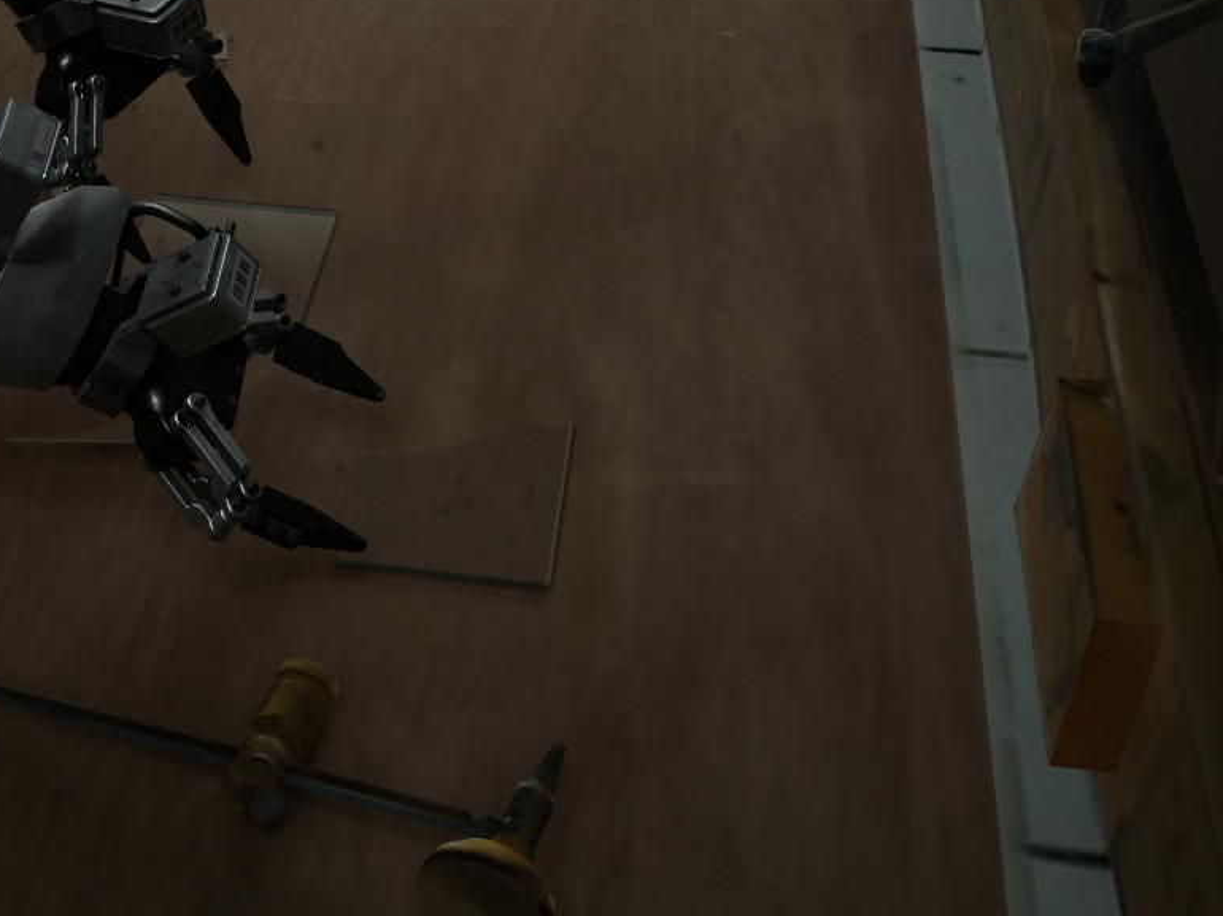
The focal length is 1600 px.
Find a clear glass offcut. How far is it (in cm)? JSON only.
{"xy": [405, 497], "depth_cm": 80.3}
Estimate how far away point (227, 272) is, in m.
0.690
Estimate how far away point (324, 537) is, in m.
0.739
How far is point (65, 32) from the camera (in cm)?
84.8
